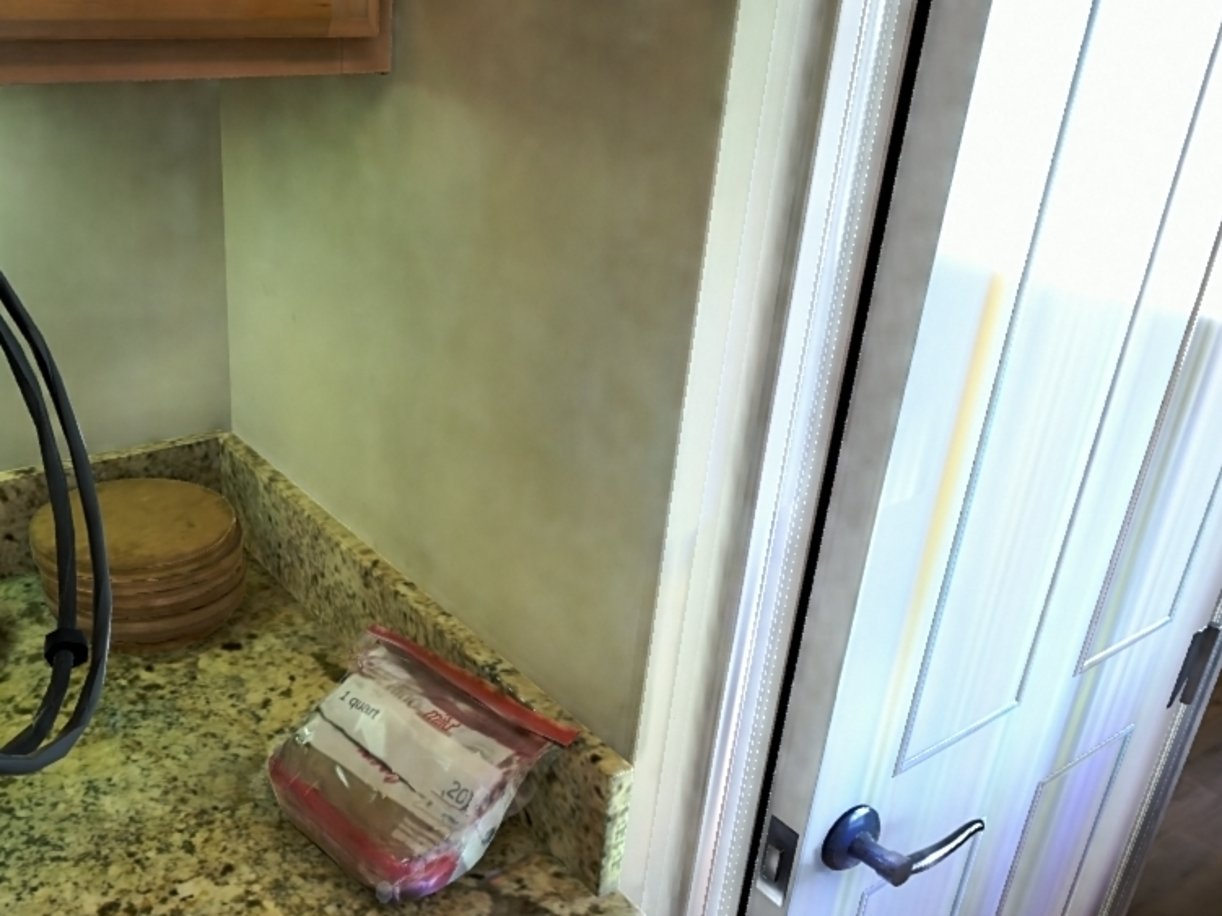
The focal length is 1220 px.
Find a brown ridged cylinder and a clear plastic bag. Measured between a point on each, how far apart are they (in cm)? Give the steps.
Brown ridged cylinder: pixel (119, 622), depth ~ 101.8 cm
Clear plastic bag: pixel (386, 729), depth ~ 83.1 cm
Gap in the image plane ~ 23.9 cm
Depth gap = 101.8 - 83.1 = 18.7 cm
Distance = sqrt(gap in the image plane**2 + depth gap**2) = sqrt(23.9**2 + 18.7**2) = 30.3 cm
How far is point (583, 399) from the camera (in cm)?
73.3
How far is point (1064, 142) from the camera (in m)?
0.686
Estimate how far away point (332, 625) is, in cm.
106.6
